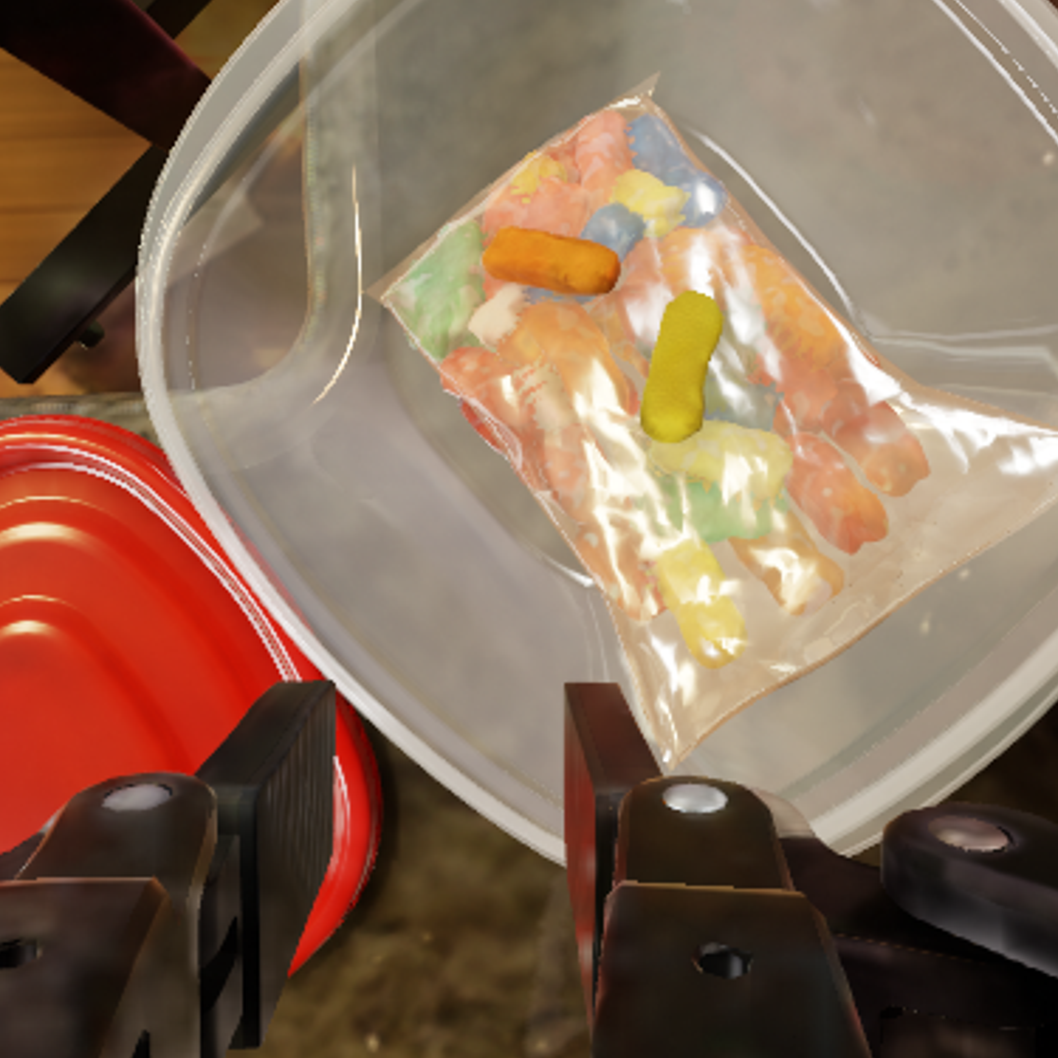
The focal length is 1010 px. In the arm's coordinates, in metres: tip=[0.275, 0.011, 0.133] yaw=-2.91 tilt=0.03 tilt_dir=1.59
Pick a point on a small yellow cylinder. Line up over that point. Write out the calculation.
Small yellow cylinder: at (667, 382)
Going straight down, the gripper lands at: (467, 617)
Gap right in the picture ≈ 0.038 m
Gap up in the picture ≈ 0.044 m
Picture right, in the arm's axes = (cos(yaw), sin(yaw)) = (cos(-2.91), sin(-2.91)) = (-0.973, -0.230)
Picture up, in the arm's axes = (-sin(yaw), cos(yaw)) = (0.230, -0.973)
Move = gap right × picture right + gap up × picture up = 0.038 × (-0.973, -0.230) + 0.044 × (0.230, -0.973) = (-0.027, -0.052) m
Target = tip + move = (0.275, 0.011) + (-0.027, -0.052) = (0.248, -0.041) m
Distance to move = √((-0.027)² + (-0.052)²) = 0.059 m
Already lined up (within 0.02 m)? 0.059 ≥ 0.02, so no
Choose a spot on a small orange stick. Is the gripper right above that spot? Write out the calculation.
Small orange stick: at (509, 258)
Going straight down, the gripper lands at: (467, 617)
Gap right in the picture ≈ 0.008 m
Gap up in the picture ≈ 0.070 m
Picture right, in the arm's axes = (cos(yaw), sin(yaw)) = (cos(-2.91), sin(-2.91)) = (-0.973, -0.230)
Picture up, in the arm's axes = (-sin(yaw), cos(yaw)) = (0.230, -0.973)
Move = gap right × picture right + gap up × picture up = 0.008 × (-0.973, -0.230) + 0.070 × (0.230, -0.973) = (0.008, -0.070) m
Target = tip + move = (0.275, 0.011) + (0.008, -0.070) = (0.283, -0.059) m
Distance to move = √(0.008² + (-0.070)²) = 0.070 m
Lined up (within 0.02 m)? 0.070 ≥ 0.02, so no
